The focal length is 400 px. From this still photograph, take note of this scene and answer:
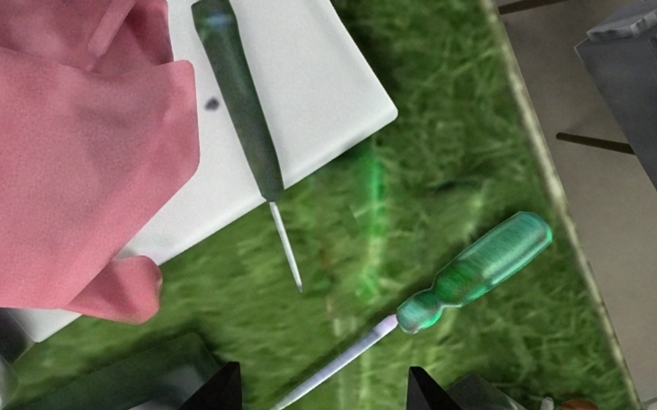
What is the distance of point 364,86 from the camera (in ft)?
0.549

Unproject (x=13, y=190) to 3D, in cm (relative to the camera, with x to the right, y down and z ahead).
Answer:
(-10.7, -0.6, 13.1)

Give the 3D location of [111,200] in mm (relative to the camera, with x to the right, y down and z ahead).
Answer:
(-77, -3, 137)

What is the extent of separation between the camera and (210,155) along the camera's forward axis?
177 millimetres

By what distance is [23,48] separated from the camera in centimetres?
14.3

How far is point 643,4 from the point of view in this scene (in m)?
0.412

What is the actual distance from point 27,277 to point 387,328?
15.4 centimetres

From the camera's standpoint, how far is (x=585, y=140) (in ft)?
2.784

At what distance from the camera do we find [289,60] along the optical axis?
16.3 centimetres

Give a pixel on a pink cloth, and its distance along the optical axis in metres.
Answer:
(67, 82), 0.124 metres

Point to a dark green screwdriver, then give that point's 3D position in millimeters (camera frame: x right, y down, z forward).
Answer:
(260, 155), at (-29, -23, 162)

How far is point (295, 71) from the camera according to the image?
0.165 m

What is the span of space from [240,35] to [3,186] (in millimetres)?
102

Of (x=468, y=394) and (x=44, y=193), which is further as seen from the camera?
(x=468, y=394)

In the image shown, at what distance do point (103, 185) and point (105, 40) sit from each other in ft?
0.163

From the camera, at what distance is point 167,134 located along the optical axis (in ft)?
0.422

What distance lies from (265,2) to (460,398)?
21.6 centimetres
